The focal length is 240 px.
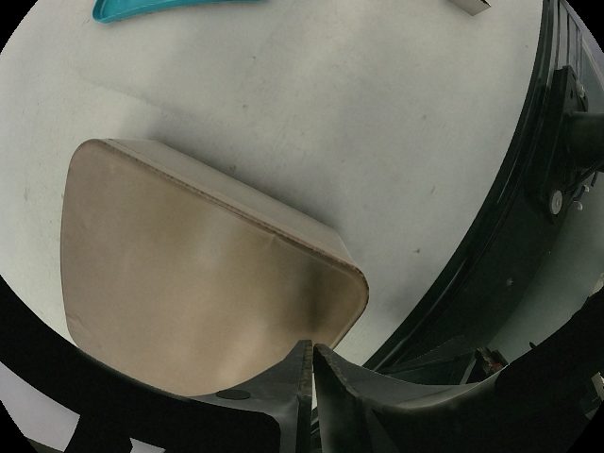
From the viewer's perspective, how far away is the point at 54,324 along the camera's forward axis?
0.199 metres

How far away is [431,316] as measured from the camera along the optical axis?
210 millimetres

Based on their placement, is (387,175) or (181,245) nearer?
(181,245)

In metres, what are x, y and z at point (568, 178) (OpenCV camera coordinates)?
(0.263, -0.047, 0.127)

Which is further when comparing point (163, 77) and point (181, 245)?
point (163, 77)

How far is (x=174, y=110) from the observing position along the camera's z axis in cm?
14.3

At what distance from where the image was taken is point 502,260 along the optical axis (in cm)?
18.7

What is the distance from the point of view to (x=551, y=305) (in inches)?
8.87

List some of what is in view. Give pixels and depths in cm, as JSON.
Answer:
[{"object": "brown box", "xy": [264, 207], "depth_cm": 12.8}]

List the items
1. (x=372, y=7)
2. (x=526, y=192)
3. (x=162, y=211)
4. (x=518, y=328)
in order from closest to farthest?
(x=162, y=211) < (x=372, y=7) < (x=526, y=192) < (x=518, y=328)

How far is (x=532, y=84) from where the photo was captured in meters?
0.148

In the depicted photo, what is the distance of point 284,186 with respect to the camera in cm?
16.3

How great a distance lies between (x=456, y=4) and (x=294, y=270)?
25.8cm

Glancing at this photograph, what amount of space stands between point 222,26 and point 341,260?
0.590ft

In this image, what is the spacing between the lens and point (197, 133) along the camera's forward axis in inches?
5.87

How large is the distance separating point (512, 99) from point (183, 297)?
0.310 meters

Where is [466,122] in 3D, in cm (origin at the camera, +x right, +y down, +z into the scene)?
(13.5, -8.6, 15.2)

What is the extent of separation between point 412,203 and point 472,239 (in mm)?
93
